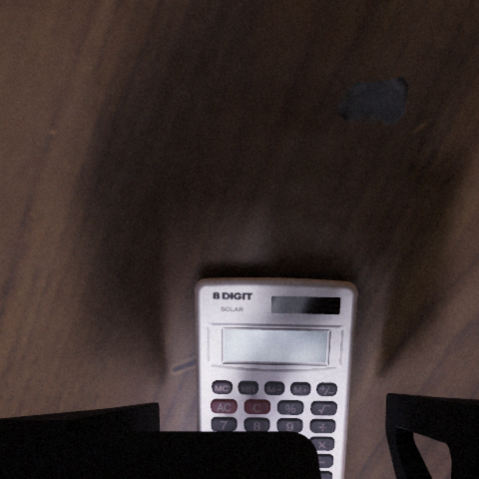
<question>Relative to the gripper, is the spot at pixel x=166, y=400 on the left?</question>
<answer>yes</answer>
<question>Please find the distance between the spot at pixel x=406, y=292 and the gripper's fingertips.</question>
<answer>6.5 cm</answer>
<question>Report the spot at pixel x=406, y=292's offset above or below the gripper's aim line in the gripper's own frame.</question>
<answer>up: 4.1 cm</answer>
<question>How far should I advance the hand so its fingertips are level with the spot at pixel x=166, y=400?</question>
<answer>2.1 cm</answer>
